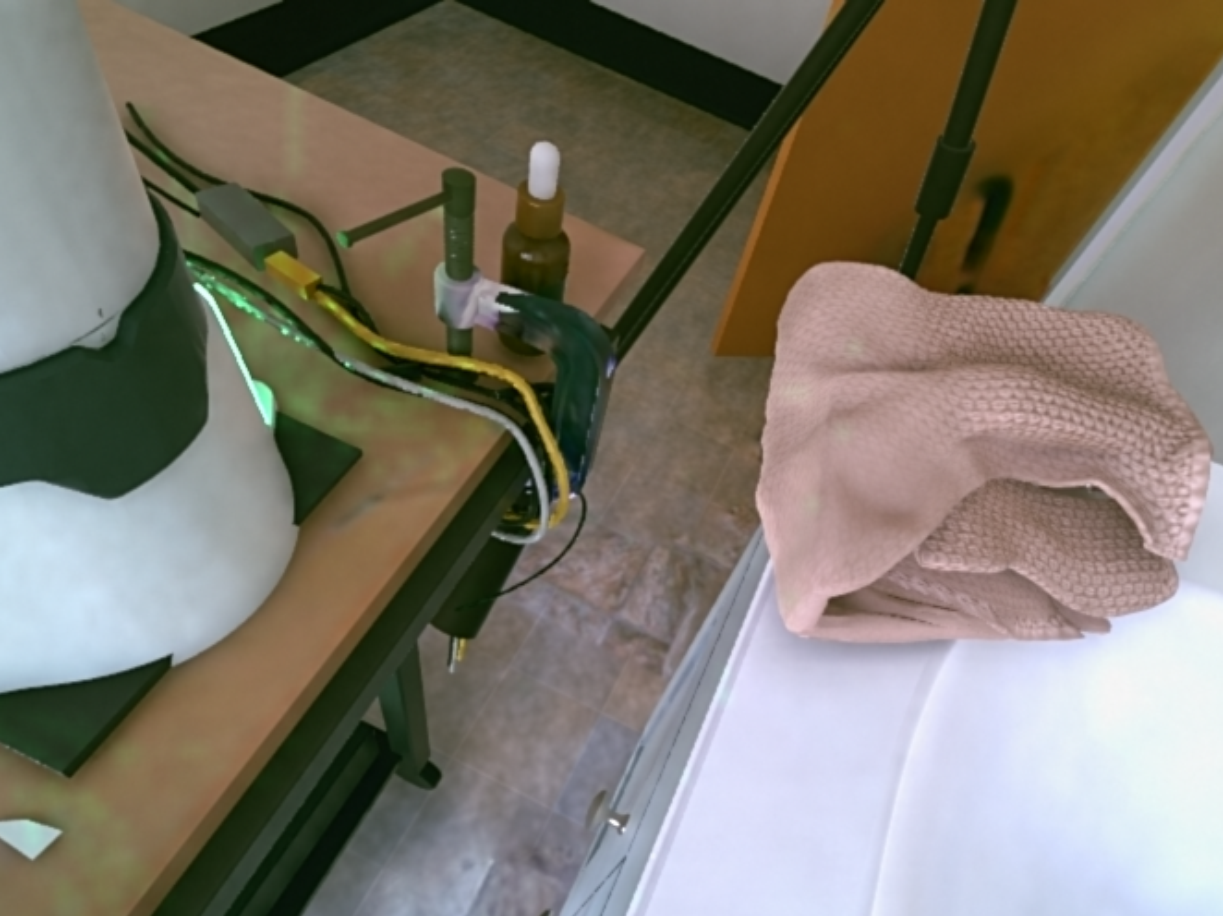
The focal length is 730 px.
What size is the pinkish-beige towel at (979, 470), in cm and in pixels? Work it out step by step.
True size ≈ 19.0 cm
Endpoints: (761, 440), (1204, 502)
Size in the image = sqrt((1204 - 761)^2 + (502 - 440)^2) = 447 px
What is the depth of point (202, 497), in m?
0.256
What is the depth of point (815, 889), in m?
0.235
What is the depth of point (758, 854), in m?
0.238
